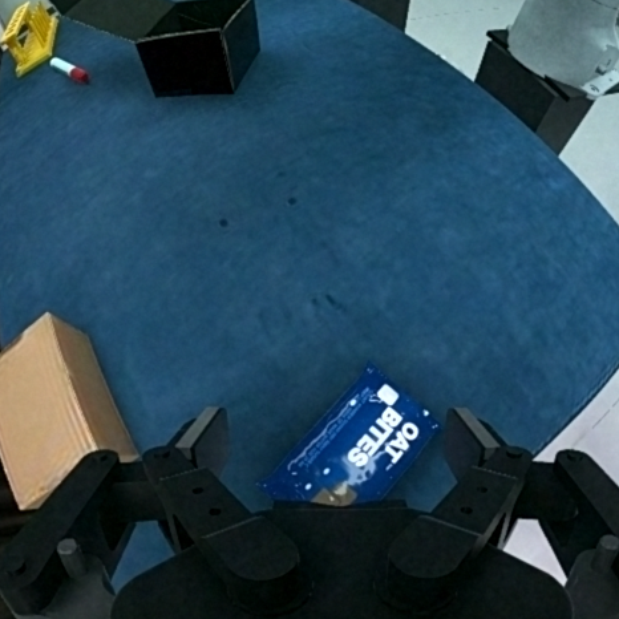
sensor-to-black box at x=197, y=60 distance: 0.337 m
the yellow test tube rack at x=47, y=31 depth: 0.523 m
est. distance the black box at x=197, y=60 to the blue snack packet at x=368, y=421: 0.384 m
depth of point x=516, y=56: 0.403 m
the blue snack packet at x=368, y=421 z-depth: 0.231 m
camera range to point x=470, y=332: 0.273 m
distant one of point x=205, y=427, point x=186, y=405: point x=186, y=405
